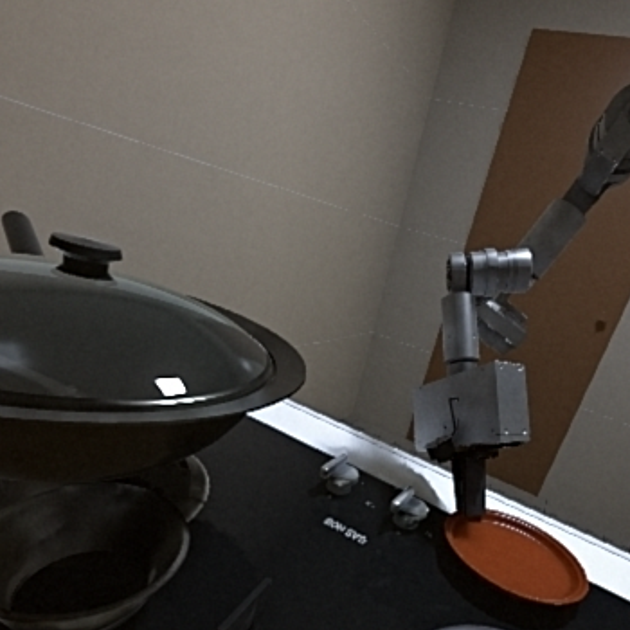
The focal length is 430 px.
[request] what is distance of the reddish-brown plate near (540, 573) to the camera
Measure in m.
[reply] 0.349
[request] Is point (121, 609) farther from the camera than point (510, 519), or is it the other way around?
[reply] point (510, 519)
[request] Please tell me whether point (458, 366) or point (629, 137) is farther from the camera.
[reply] point (629, 137)
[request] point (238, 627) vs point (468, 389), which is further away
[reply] point (468, 389)
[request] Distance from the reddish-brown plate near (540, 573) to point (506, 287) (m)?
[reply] 0.328
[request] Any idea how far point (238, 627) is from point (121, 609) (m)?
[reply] 0.069
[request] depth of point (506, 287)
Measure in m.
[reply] 0.517
